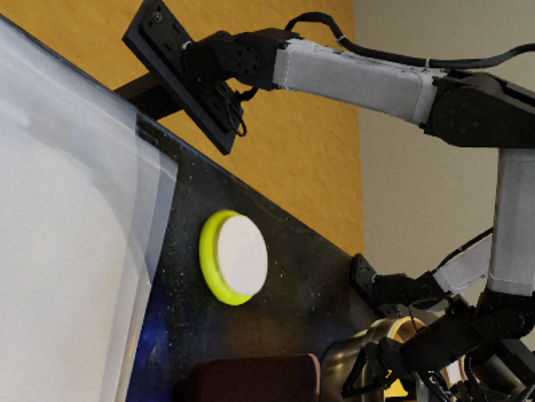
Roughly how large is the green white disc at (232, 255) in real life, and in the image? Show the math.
Real span: about 13.4 cm
Edge pixels: (232, 210), (232, 305)
Apparent span = 305 - 210 = 95 px
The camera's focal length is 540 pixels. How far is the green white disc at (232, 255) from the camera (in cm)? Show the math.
Depth = focal length * real span / apparent span = 540 * 13.4 / 95 = 76.2 cm
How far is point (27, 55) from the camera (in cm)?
54.7
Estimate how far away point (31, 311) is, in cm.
49.1
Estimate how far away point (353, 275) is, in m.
1.059
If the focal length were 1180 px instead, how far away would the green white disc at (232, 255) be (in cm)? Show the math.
Depth = focal length * real span / apparent span = 1180 * 13.4 / 95 = 166.4 cm
